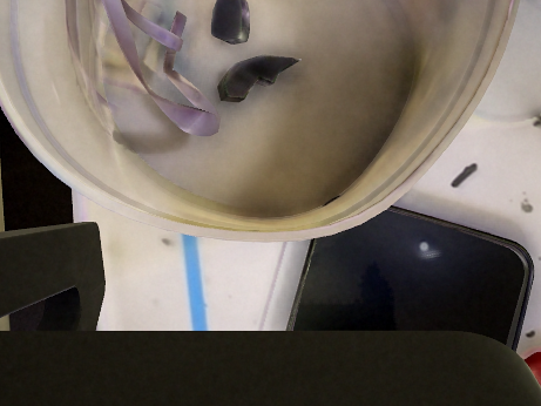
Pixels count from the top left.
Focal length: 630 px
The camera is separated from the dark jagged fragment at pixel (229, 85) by 24.7 centimetres.
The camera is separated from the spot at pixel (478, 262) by 23.5 centimetres.
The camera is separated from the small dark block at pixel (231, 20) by 25.4 centimetres.
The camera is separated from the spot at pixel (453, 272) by 23.5 centimetres.
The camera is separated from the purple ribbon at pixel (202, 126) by 22.4 centimetres.
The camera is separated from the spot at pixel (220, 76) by 25.4 centimetres.
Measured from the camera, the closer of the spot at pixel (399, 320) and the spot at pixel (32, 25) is the spot at pixel (32, 25).
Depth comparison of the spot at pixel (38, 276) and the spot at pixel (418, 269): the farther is the spot at pixel (418, 269).
